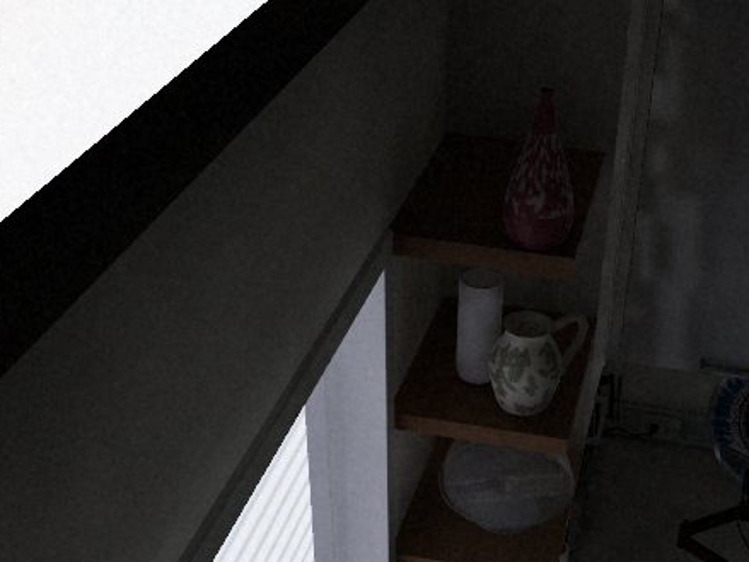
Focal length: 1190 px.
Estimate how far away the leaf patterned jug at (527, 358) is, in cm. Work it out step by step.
Actual size ≈ 18.5 cm
Edge pixels: (501, 406), (550, 317)
Size in pixels = √((550 − 501)² + (406 − 317)²) = 102 px
Depth = focal length × actual size ÷ size in pixels = 1190 × 18.5 ÷ 102 = 215.8 cm
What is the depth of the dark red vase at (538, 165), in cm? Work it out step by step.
Actual size ≈ 23.1 cm
Edge pixels: (538, 101), (538, 248)
Size in pixels = 248 − 101 = 147 px
Depth = focal length × actual size ÷ size in pixels = 1190 × 23.1 ÷ 147 = 187.0 cm
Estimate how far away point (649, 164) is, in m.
2.686
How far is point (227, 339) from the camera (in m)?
1.329
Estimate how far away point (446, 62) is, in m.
2.168
